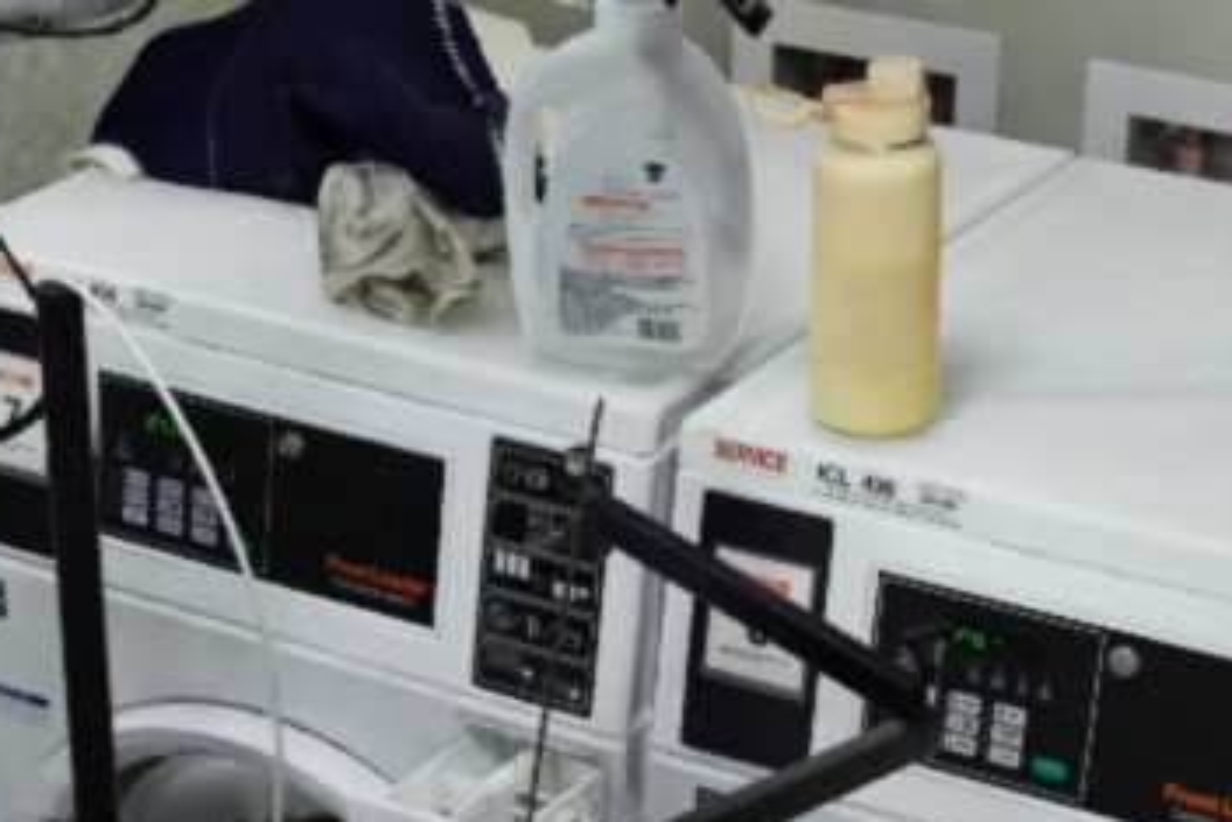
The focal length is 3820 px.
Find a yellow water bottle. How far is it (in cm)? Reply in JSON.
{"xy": [883, 309], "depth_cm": 266.4}
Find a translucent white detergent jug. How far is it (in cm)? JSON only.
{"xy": [670, 173], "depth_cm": 271.9}
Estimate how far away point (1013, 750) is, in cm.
266.9
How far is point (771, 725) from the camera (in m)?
2.766
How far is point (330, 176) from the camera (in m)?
3.017
